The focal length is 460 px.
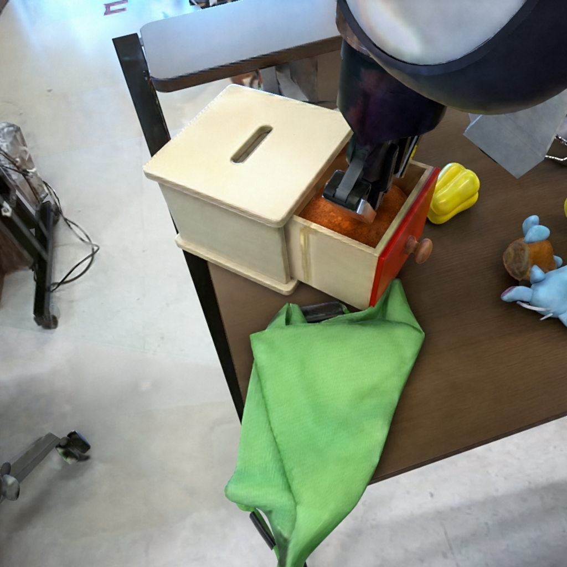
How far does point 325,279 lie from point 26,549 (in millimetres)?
988

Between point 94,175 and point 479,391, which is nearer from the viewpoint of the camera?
point 479,391

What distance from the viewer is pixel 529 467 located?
977 millimetres

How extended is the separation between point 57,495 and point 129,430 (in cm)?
20.0

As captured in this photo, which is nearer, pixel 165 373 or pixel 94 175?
pixel 165 373

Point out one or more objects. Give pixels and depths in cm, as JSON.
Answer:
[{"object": "green cloth", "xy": [335, 415], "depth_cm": 35.7}, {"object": "wooden box", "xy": [280, 158], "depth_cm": 40.4}]

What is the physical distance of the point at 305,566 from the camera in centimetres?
80.5

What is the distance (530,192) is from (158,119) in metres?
0.45

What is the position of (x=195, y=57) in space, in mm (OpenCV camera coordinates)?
(-95, -243, 491)

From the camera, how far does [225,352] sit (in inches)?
26.32

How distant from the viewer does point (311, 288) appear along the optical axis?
45.3cm

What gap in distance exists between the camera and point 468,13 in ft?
0.35

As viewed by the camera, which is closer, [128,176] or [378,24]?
[378,24]

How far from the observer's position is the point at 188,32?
0.53m

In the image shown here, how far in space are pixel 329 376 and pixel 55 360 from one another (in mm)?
1104

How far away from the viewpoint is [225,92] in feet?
1.55

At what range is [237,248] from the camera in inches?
17.40

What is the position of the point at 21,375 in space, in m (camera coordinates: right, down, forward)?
(-0.706, 0.248, 1.228)
